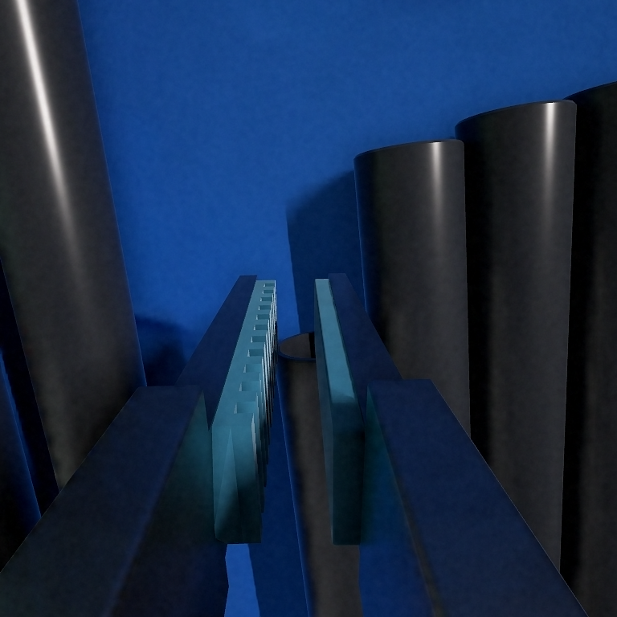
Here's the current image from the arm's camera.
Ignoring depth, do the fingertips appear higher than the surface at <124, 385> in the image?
yes

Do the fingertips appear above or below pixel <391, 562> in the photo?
above

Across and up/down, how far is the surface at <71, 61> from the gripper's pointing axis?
45 millimetres to the left, 49 millimetres up

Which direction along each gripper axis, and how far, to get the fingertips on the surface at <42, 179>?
50 millimetres to the left, 27 millimetres up, 7 millimetres forward

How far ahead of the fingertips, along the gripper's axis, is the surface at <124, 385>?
about 5 millimetres

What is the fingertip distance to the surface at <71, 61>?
about 69 millimetres

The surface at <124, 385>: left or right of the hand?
left

